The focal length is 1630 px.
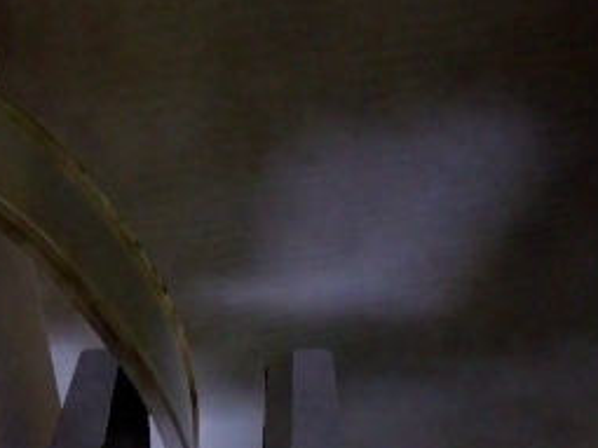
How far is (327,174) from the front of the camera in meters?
0.322

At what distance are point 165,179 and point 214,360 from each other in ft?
0.199

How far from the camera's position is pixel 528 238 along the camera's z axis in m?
0.350

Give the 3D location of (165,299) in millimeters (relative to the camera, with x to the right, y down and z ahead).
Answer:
(-15, 8, 177)

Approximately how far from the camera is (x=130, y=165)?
12.14 inches

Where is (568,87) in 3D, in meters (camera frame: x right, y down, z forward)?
(0.053, -0.026, 0.317)

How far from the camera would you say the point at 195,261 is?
0.333 metres

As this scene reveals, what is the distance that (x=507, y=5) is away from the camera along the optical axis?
29.8 centimetres

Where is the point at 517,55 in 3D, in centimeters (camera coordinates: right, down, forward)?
(4.1, -3.2, 30.8)

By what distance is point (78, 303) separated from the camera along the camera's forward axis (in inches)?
6.10

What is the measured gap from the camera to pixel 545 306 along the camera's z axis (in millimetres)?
370

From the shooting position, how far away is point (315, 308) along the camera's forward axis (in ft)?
1.159

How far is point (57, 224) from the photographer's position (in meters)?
0.156
